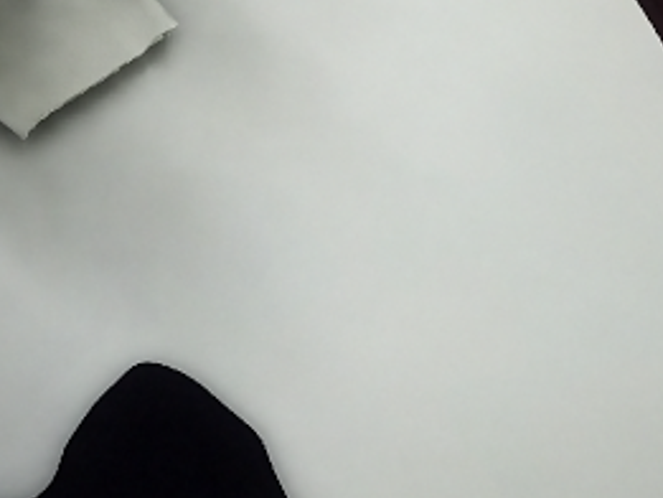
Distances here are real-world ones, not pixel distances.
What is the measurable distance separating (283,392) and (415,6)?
35.8 cm

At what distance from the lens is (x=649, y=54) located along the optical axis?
3.635 ft

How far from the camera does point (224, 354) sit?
90.6cm

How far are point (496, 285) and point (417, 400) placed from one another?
118 mm

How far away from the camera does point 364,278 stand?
3.136ft

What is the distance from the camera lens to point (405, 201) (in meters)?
0.987

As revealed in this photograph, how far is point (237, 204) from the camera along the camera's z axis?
0.945 metres

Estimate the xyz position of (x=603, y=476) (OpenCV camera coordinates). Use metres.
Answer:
(0.212, 0.177, 0.960)

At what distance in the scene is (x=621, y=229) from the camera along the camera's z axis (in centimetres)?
103.8

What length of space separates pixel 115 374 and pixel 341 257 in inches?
7.57

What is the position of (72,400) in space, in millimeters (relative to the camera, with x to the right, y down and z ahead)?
(-175, 102, 865)

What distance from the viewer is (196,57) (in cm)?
97.5

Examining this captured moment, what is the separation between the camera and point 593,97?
3.523 feet

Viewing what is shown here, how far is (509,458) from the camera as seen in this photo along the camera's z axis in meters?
0.943

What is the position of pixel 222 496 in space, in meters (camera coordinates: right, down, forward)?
(-0.071, 0.163, 0.839)
